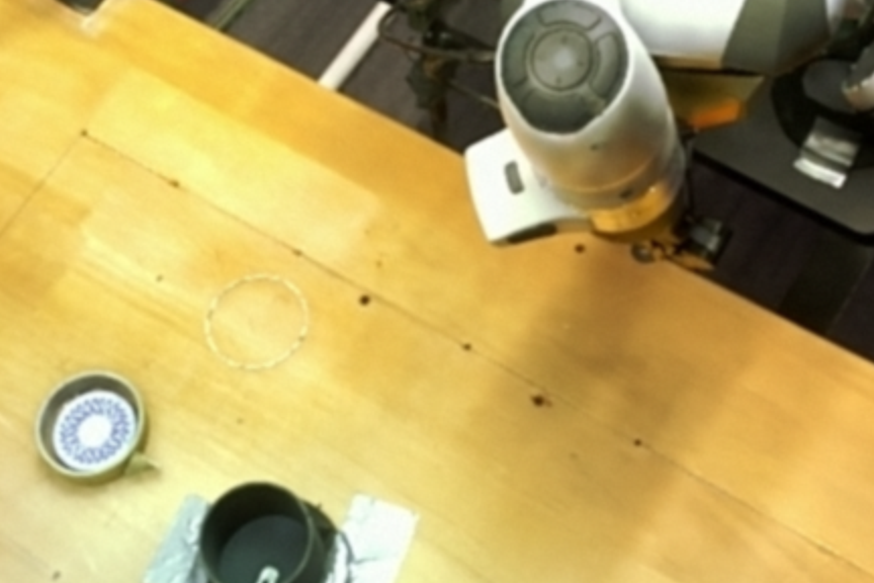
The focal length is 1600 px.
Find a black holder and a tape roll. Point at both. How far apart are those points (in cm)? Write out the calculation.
Black holder: at (286, 523), depth ≈ 115.1 cm
Tape roll: at (112, 472), depth ≈ 117.5 cm
Difference across the image ≈ 13.3 cm
Depth difference = 117.5 − 115.1 = 2.4 cm
Total distance = √(difference across the image² + depth difference²) = √(13.3² + 2.4²) = 13.5 cm
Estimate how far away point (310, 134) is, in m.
1.344
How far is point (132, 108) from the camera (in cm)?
138.0
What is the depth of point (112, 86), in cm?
139.6
